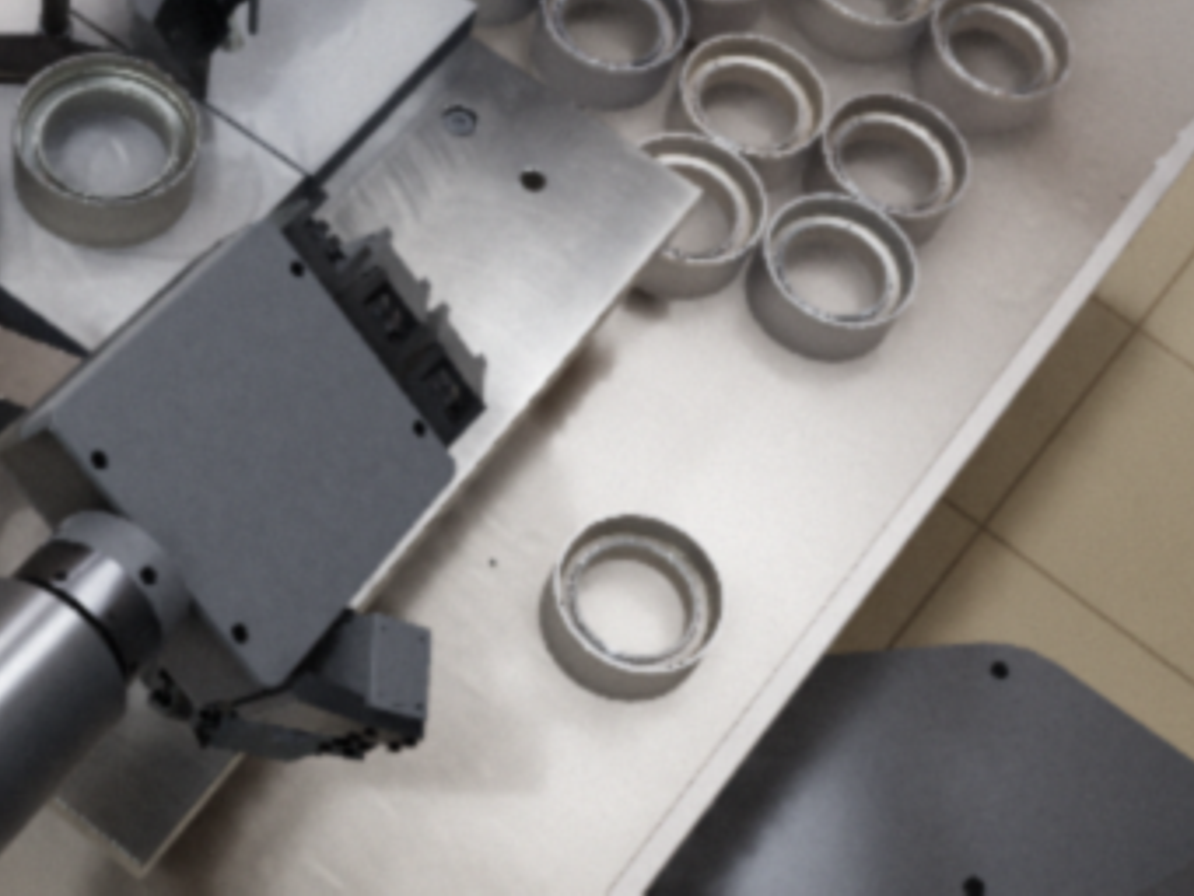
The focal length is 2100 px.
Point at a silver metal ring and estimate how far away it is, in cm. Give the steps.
Location: (589, 547)
Edge pixels: (590, 692), (675, 521)
Apparent size = √((675 - 590)² + (692 - 521)²) = 191 px
Actual size ≈ 7.7 cm
Distance from the camera = focal length · actual size / apparent size = 2100 · 7.7 / 191 = 84.7 cm
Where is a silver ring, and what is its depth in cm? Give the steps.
Location: (75, 85)
Edge pixels: (105, 53), (105, 248)
Apparent size = 248 - 53 = 195 px
Actual size ≈ 7.7 cm
Distance from the camera = focal length · actual size / apparent size = 2100 · 7.7 / 195 = 82.9 cm
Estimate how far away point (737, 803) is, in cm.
124.1
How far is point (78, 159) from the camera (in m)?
0.81
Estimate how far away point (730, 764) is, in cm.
82.5
